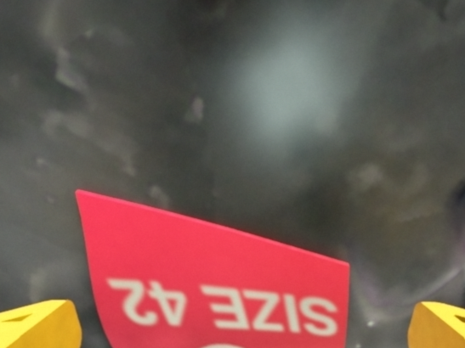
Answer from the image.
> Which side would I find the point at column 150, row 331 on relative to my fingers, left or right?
Left.
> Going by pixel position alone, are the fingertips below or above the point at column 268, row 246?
Below.
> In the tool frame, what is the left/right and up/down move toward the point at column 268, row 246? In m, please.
Right 0.006 m and up 0.016 m.
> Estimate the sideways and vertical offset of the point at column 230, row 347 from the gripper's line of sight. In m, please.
Left 0.005 m and down 0.022 m.
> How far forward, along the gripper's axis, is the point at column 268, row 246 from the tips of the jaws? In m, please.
0.008 m.
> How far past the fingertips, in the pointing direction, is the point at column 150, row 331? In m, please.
0.007 m.
